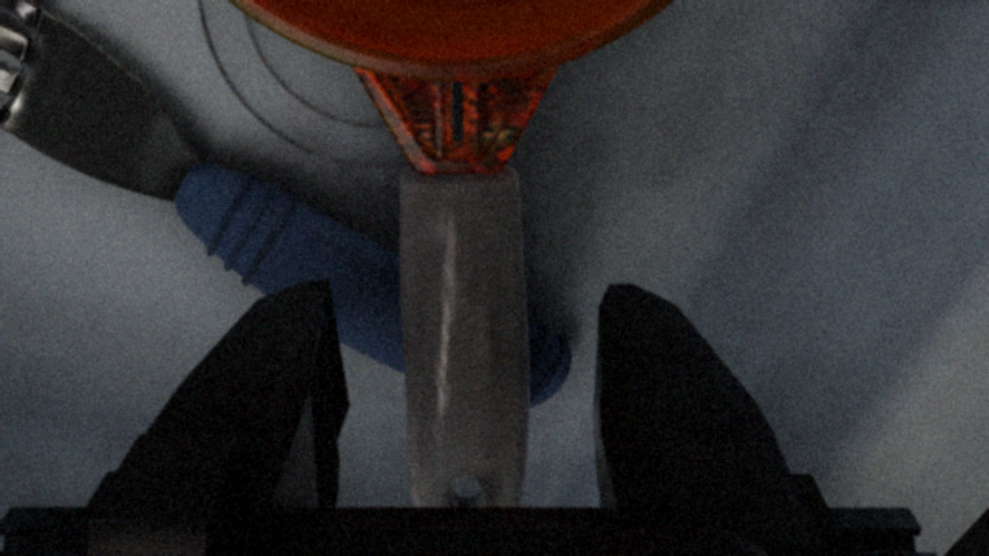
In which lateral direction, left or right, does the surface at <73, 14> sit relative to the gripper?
left

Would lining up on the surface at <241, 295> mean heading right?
No.

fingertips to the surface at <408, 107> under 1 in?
No.

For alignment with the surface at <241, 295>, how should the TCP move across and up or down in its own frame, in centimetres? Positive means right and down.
[-4.8, 1.3]

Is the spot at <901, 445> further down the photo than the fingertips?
Yes.

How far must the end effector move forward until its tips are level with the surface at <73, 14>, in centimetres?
4.2

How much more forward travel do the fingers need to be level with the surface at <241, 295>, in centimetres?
4.2

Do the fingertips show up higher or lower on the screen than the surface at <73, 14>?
Lower.

